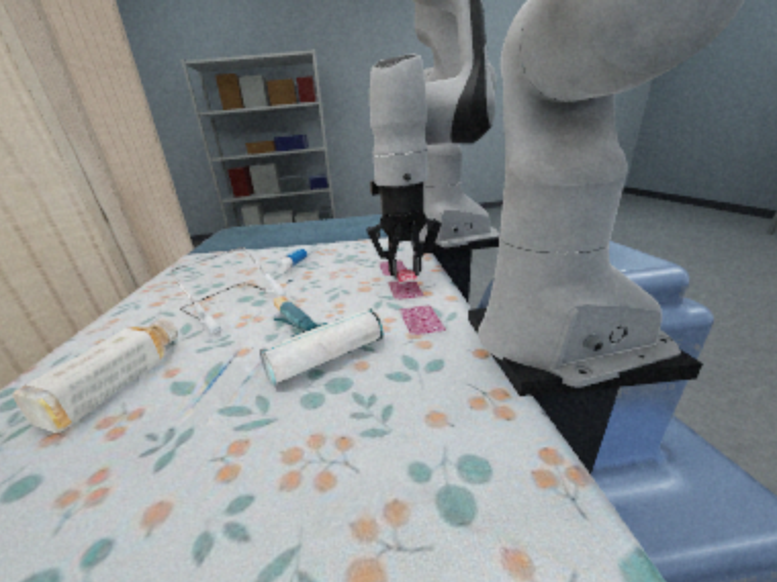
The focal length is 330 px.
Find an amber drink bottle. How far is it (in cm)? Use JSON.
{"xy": [46, 409], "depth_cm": 36.1}
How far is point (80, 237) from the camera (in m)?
0.84
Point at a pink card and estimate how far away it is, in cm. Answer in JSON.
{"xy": [418, 319], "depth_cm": 53.4}
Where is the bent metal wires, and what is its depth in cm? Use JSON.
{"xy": [197, 307], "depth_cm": 55.7}
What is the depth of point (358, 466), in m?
0.31
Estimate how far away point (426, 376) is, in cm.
41.3
